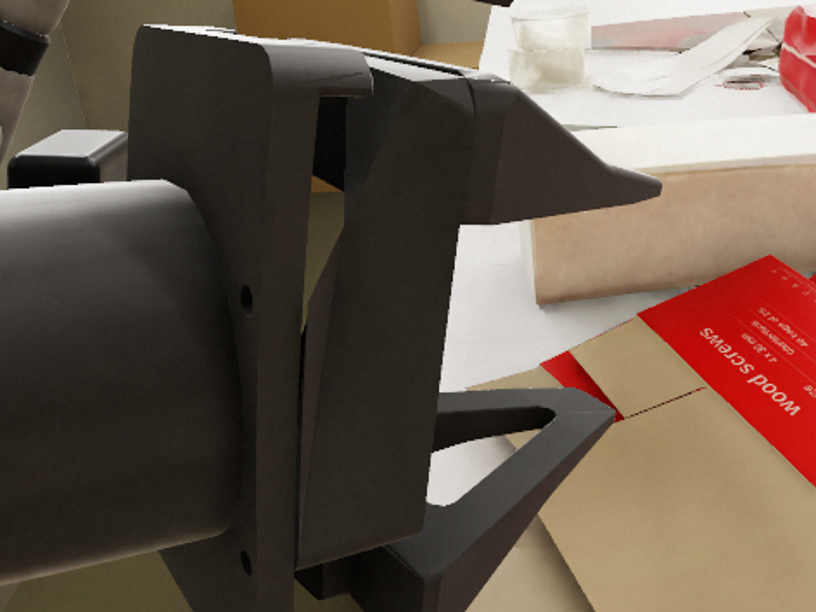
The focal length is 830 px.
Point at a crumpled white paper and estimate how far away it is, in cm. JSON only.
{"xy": [657, 73], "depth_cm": 92.7}
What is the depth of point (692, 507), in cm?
32.6
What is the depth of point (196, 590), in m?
0.138
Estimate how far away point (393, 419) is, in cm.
11.6
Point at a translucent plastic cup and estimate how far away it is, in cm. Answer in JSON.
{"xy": [548, 21], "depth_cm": 86.4}
